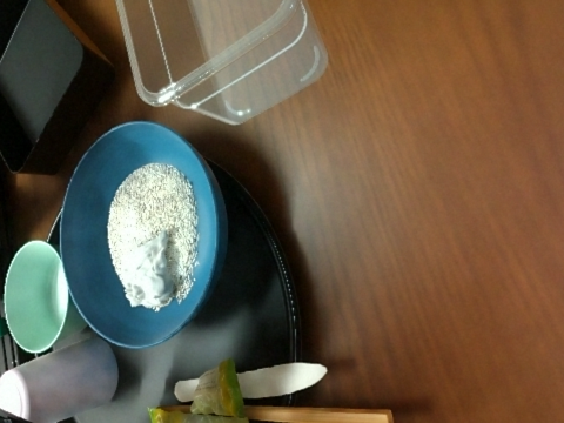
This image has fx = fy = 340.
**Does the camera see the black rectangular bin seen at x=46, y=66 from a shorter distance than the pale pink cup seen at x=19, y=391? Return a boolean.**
false

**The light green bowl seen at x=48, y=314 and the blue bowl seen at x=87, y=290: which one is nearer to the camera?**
The blue bowl is nearer.

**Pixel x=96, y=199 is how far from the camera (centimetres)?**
Its depth is about 36.1 centimeters.

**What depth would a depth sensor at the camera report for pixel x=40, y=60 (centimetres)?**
I'd say 47.4 centimeters.

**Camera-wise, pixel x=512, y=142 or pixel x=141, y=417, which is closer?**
Pixel x=512, y=142 is closer.

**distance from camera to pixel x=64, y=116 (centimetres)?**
Roughly 38.8 centimeters.

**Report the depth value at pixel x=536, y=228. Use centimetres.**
Maybe 22.2 centimeters.

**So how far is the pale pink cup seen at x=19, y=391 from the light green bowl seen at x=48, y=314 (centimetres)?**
Somewhere around 13.0 centimeters.

